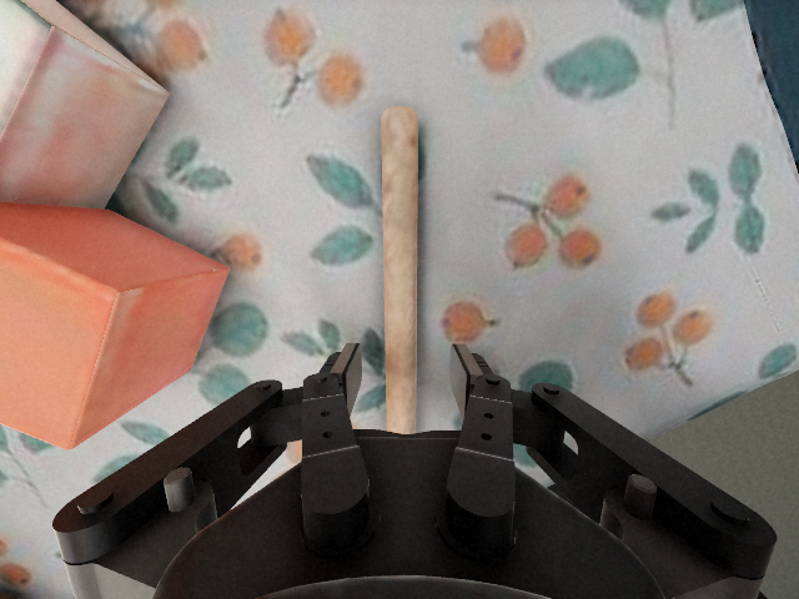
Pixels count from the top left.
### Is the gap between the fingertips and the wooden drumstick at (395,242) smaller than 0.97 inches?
no

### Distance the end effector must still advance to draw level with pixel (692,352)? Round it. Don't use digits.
one inch

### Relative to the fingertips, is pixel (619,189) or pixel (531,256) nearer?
pixel (531,256)

